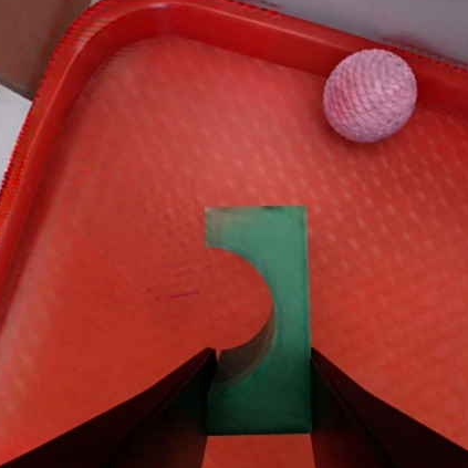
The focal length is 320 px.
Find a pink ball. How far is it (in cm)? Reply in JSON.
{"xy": [374, 87], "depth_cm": 12.7}
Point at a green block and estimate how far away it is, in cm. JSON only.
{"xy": [242, 397], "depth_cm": 8.2}
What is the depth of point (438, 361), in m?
0.155
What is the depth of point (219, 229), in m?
0.086
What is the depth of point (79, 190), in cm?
16.2
